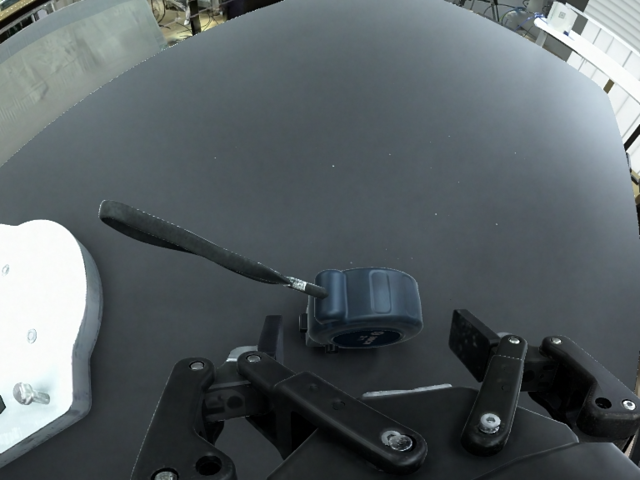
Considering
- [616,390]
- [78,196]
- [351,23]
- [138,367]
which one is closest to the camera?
[616,390]

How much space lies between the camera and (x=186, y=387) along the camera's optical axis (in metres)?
0.084

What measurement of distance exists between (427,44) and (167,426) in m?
0.561

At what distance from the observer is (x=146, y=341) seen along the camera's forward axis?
0.592ft

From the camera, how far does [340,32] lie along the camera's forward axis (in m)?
0.430

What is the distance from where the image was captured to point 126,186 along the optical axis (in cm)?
24.3

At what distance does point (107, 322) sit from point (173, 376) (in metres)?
0.137

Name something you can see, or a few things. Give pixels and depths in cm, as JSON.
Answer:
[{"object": "blue measuring tape", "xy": [370, 306], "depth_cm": 14.1}]

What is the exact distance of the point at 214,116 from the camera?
296 millimetres

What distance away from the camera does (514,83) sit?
41.2 centimetres

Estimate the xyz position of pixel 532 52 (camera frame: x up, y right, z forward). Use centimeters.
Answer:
(41.5, 47.2, 52.9)

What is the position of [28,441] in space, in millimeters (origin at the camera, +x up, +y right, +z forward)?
(-126, -183, 116)

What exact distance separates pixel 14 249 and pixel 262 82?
301mm

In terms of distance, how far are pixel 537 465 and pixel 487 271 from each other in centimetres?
22.3

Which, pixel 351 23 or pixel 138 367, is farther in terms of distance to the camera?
pixel 351 23

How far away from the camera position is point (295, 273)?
0.706ft

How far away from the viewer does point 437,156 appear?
0.951 ft
